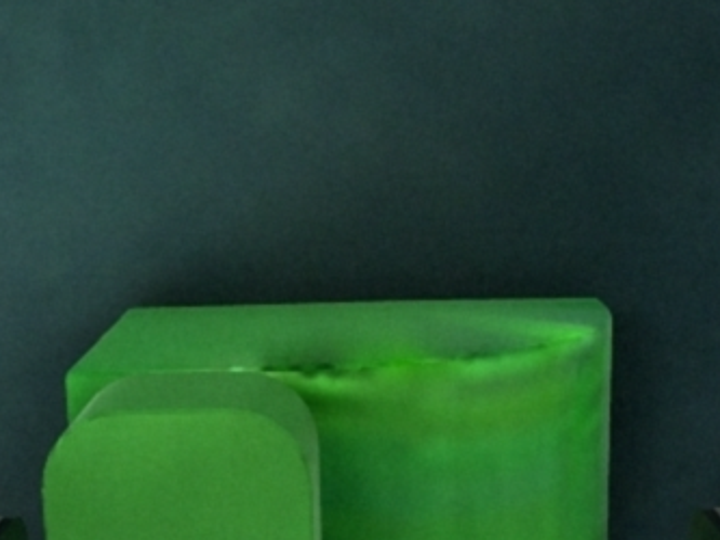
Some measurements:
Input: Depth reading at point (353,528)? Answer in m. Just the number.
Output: 0.126
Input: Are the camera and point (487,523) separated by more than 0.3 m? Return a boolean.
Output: false
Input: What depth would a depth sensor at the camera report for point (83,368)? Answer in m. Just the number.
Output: 0.125
